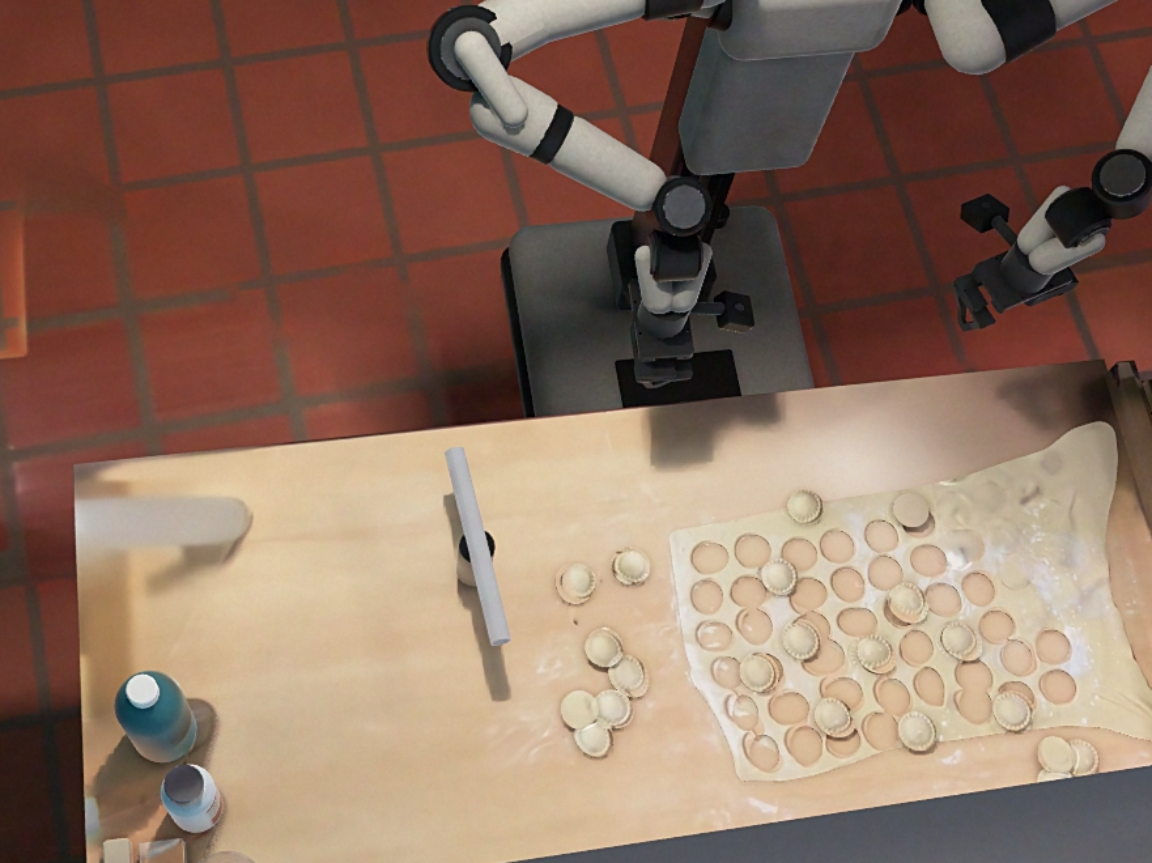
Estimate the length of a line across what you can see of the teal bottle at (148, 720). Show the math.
Physical size ~ 7.6 cm
Edges: (126, 735), (185, 697)
Size in the image = sqrt((185 - 126)**2 + (735 - 697)**2) = 70 px
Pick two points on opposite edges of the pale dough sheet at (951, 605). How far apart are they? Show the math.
Physical size ~ 55.1 cm
Edges: (684, 644), (1111, 583)
Size in the image = sqrt((1111 - 684)**2 + (644 - 583)**2) = 431 px
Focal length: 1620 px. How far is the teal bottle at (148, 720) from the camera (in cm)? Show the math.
Depth = focal length * physical size / size in the image = 1620 * 7.6 / 70 = 175.9 cm
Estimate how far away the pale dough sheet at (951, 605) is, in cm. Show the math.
Depth = focal length * physical size / size in the image = 1620 * 55.1 / 431 = 207.1 cm
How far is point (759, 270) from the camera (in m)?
2.769
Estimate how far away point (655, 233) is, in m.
1.798
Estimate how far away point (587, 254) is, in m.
2.761
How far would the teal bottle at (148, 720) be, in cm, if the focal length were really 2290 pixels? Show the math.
Depth = focal length * physical size / size in the image = 2290 * 7.6 / 70 = 248.6 cm
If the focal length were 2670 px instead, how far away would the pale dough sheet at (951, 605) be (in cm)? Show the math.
Depth = focal length * physical size / size in the image = 2670 * 55.1 / 431 = 341.3 cm
